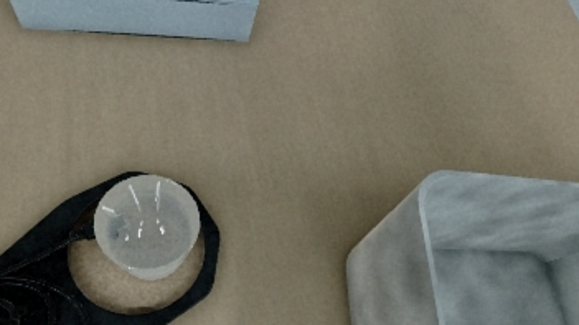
To grasp the translucent cup, what opening width is needed? I need it in inches.
Around 3 inches, I'd say.
Along the viewing direction, how far away is the translucent cup? I need it in inches.
13 inches or so.
